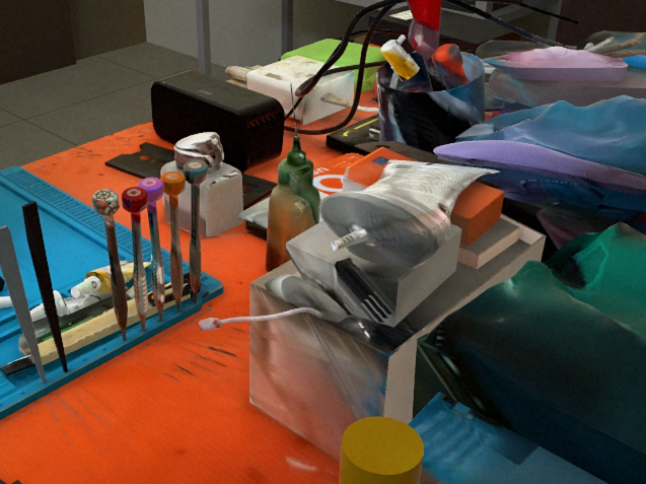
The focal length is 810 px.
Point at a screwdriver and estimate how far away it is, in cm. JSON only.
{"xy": [136, 196], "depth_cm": 48.9}
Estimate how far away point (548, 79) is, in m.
0.636
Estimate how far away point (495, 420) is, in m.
0.393
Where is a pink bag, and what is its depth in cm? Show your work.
Position in the image: (528, 66)
Edges: (487, 63), (626, 63)
Apparent size = 626 - 487 = 139 px
Physical size: about 10.8 cm
Depth = focal length * physical size / apparent size = 810 * 10.8 / 139 = 62.9 cm
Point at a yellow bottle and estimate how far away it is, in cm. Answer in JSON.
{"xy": [387, 471], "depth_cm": 24.8}
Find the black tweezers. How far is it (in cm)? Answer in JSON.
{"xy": [37, 253], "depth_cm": 46.9}
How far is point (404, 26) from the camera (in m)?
1.086
